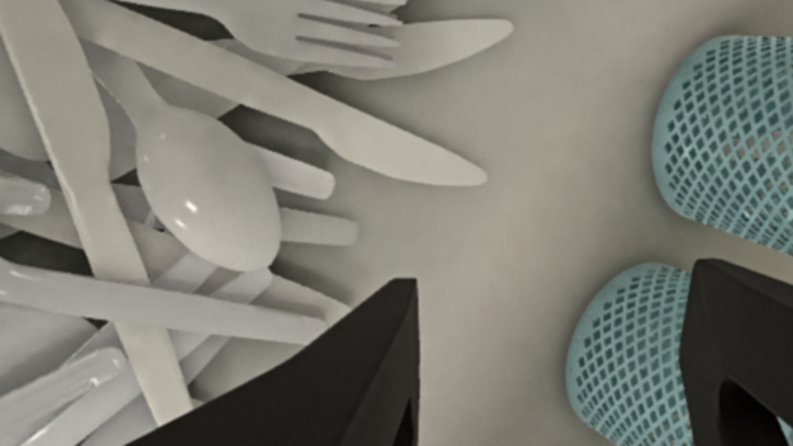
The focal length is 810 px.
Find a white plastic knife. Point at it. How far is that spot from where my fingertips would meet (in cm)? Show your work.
Where the fingertips would meet: pixel (550, 316), depth ≈ 9.6 cm
White plastic knife: pixel (62, 86), depth ≈ 20.3 cm
Forward = object depth - fingertip depth = 20.3 - 9.6 = 10.7 cm
Right of the fingertips ≈ -11.0 cm
Down from the fingertips ≈ -5.0 cm
Total distance = sqrt(forward^2 + right^2 + down^2) = sqrt(10.7^2 + (-11.0)^2 + (-5.0)^2) = 16.1 cm
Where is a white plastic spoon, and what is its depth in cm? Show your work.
Position in the image: (235, 235)
Edges: (137, 169), (225, 125)
Span in pixels = sqrt((225 - 137)^2 + (169 - 125)^2) = 98 px
True span ≈ 2.8 cm
Depth = focal length * true span / span in pixels = 810 * 2.8 / 98 = 23.1 cm
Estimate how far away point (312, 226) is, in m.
0.267
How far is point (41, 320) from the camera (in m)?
0.229
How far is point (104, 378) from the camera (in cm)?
22.7
